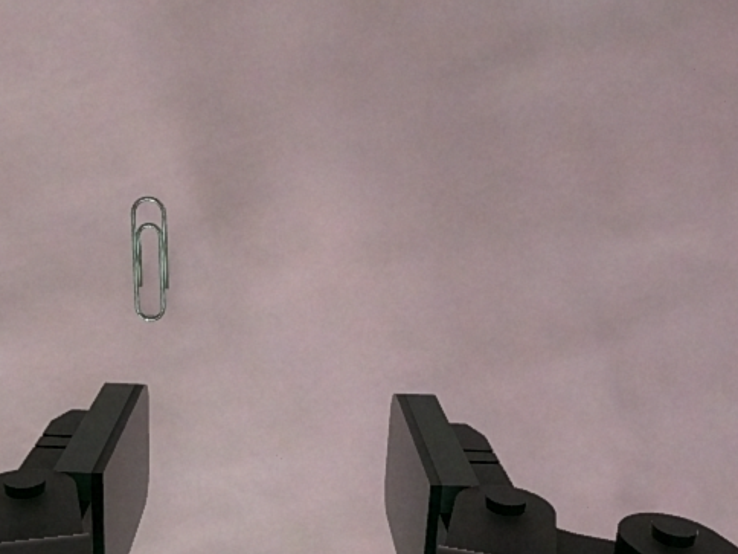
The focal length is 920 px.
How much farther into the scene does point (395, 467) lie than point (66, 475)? 37 millimetres
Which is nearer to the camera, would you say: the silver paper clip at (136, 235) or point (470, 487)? point (470, 487)
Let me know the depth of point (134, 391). 143 millimetres
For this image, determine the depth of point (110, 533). 120 millimetres
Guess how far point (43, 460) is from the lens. 125 millimetres
